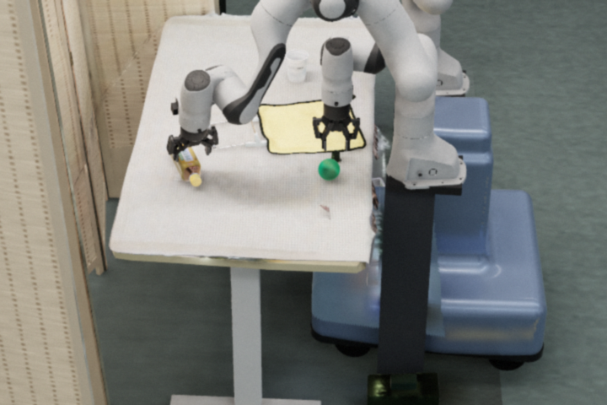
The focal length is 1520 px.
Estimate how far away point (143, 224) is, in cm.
417.6
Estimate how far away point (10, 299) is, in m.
4.04
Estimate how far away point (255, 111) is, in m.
4.10
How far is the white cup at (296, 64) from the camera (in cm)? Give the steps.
True size ≈ 10.3 cm
Edge pixels: (296, 49), (296, 82)
Size in pixels = 82 - 49 = 33 px
Depth = focal length · true size / size in pixels = 1520 · 10.3 / 33 = 474.4 cm
